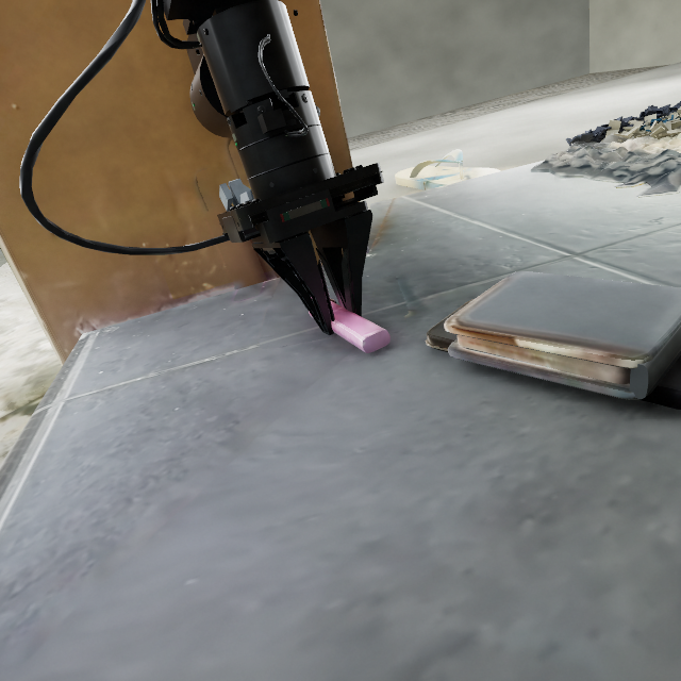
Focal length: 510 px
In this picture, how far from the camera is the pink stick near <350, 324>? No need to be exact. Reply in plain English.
Its depth is about 35 centimetres.
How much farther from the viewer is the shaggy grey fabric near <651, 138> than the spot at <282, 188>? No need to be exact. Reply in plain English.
Just about 40 centimetres.
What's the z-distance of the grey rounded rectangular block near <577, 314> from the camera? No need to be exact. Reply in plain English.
About 26 centimetres from the camera.
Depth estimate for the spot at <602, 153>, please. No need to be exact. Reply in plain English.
About 67 centimetres from the camera.
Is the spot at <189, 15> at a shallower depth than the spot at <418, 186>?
Yes.
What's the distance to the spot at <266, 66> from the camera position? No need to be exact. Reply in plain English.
30 centimetres from the camera.
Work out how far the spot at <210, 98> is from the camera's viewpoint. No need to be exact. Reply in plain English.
The camera is 35 centimetres from the spot at <210, 98>.
